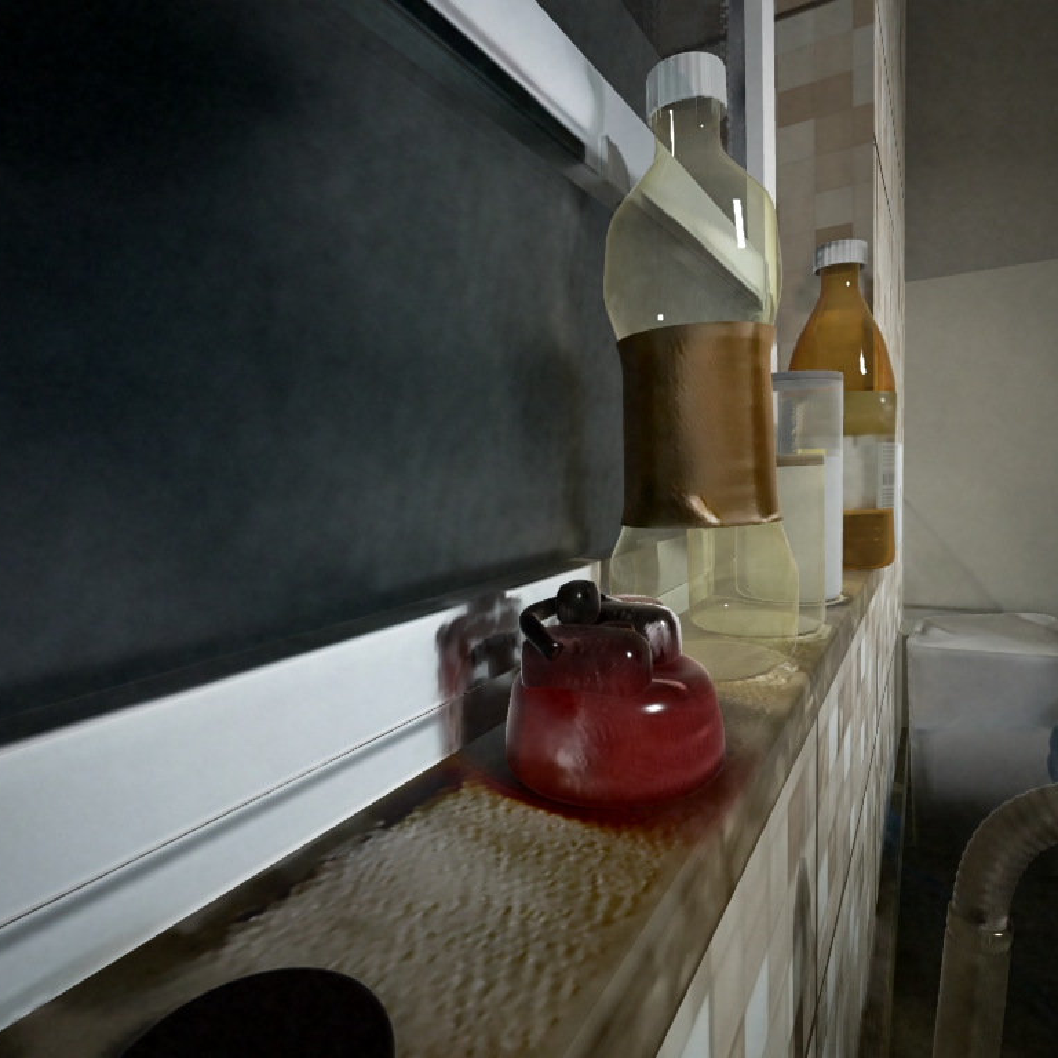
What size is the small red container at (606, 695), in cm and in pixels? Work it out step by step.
Real size ≈ 5.3 cm
Edges: (607, 808), (633, 602)
Apparent size = √((633 - 607)² + (808 - 602)²) = 208 px
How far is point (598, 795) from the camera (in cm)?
14.5
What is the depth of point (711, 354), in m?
0.223
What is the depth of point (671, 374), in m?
0.227
